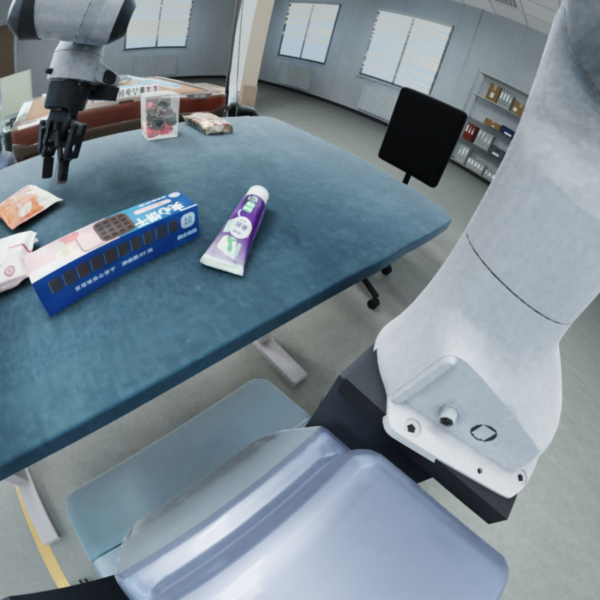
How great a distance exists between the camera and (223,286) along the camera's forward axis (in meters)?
0.321

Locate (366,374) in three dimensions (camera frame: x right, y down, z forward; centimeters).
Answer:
(5.7, 6.5, 25.3)

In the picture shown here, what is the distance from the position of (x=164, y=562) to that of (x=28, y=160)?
82.4 centimetres

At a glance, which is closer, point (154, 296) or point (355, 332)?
point (154, 296)

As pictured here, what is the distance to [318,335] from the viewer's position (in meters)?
1.270

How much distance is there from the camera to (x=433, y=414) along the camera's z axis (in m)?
0.218

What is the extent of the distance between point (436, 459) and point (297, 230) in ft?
1.109

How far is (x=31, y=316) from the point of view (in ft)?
0.758

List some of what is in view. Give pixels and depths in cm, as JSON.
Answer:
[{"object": "blue cookie box", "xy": [122, 241], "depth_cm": 27.7}, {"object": "clear box", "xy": [165, 107], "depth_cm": 55.9}, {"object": "purple toothpaste tube", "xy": [233, 244], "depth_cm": 34.9}]

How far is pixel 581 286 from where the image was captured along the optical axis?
120 mm

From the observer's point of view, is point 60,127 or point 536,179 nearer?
point 536,179

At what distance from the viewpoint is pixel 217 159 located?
55.9 centimetres

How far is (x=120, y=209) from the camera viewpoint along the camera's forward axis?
382 millimetres

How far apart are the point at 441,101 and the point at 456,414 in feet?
4.627

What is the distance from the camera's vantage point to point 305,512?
16.4cm

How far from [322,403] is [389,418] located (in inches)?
4.33

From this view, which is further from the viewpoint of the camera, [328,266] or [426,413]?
[328,266]

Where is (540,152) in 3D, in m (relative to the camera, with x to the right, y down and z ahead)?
(0.131, -0.080, 0.115)
